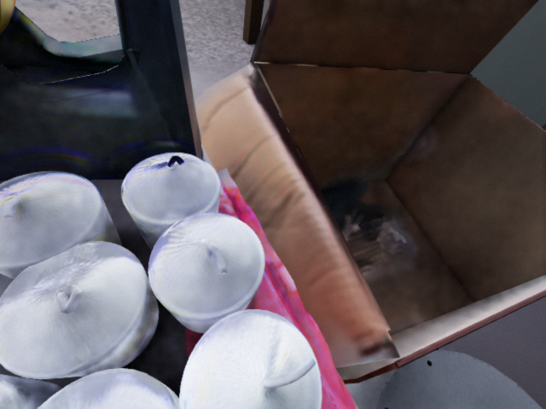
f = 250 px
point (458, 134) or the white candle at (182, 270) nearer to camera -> The white candle at (182, 270)
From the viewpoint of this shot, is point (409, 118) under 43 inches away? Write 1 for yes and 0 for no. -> 1
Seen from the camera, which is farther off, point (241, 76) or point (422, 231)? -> Point (422, 231)
